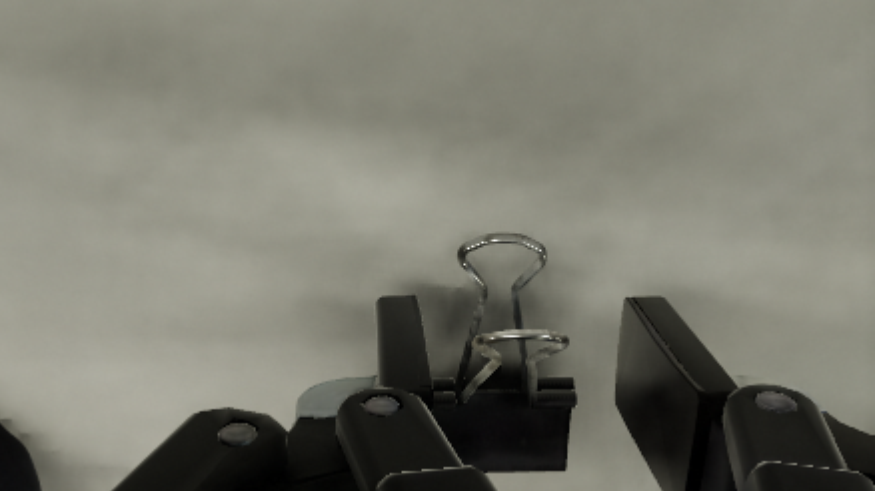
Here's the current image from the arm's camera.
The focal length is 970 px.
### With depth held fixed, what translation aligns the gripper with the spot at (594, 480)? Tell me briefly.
Correction is 2.8 cm to the right and 5.7 cm down.

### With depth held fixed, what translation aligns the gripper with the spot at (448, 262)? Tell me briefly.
Correction is 1.2 cm to the left and 1.2 cm up.

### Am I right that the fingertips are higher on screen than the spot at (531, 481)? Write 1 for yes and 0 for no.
1.

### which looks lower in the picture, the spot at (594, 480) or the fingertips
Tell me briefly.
In the picture, the spot at (594, 480) appears lower than the fingertips.

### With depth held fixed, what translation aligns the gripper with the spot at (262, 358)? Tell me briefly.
Correction is 4.8 cm to the left and 1.3 cm down.

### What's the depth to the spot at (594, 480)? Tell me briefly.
Estimated at 23.2 cm.

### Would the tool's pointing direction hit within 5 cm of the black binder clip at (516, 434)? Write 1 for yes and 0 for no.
1

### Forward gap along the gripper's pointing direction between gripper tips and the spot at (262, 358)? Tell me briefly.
1.9 cm more.

